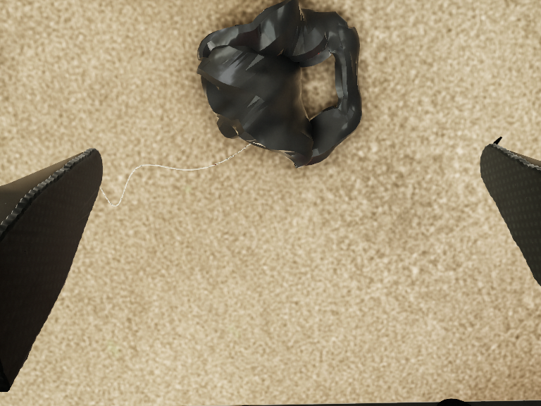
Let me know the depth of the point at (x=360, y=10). about 209 mm
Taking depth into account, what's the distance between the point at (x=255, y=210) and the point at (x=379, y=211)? about 54 mm
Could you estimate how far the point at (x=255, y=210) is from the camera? about 221 mm
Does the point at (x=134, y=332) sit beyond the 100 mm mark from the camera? yep
